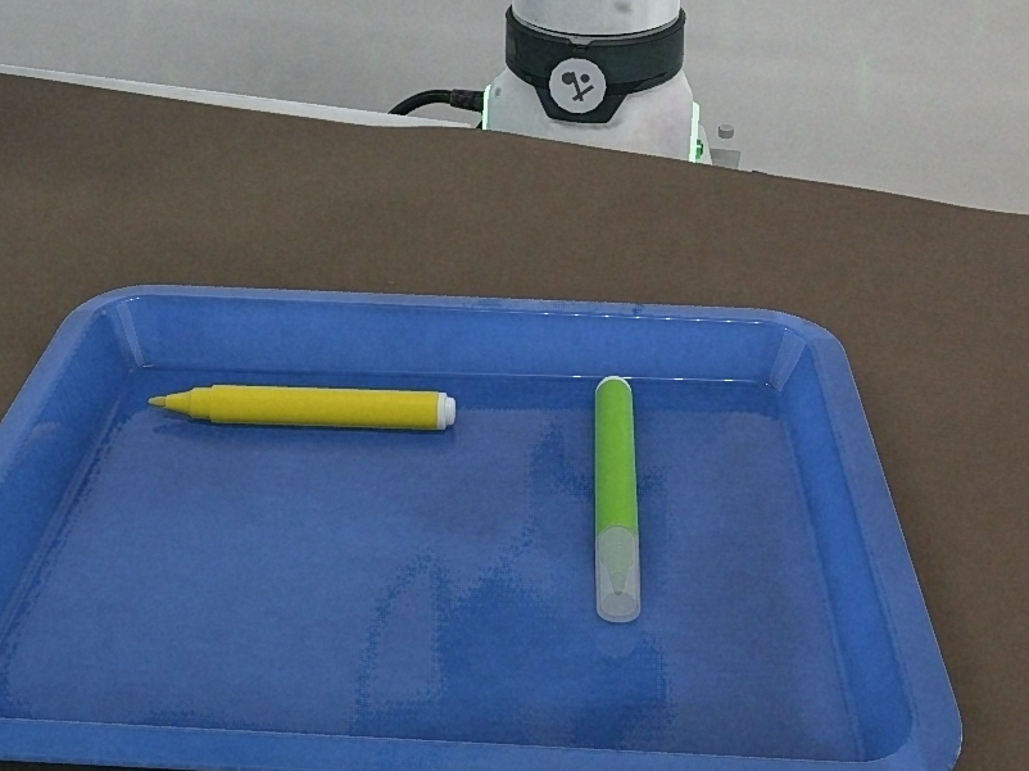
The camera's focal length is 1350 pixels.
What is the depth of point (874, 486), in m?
0.484
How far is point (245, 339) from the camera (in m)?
0.592
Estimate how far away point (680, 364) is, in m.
0.584
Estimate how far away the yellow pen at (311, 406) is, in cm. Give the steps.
Actual size ≈ 12.7 cm
Endpoints: (149, 401), (455, 411)
Apparent size = √((455 − 149)² + (411 − 401)²) = 306 px
Distance from the camera = focal length × actual size ÷ apparent size = 1350 × 12.7 ÷ 306 = 56.0 cm
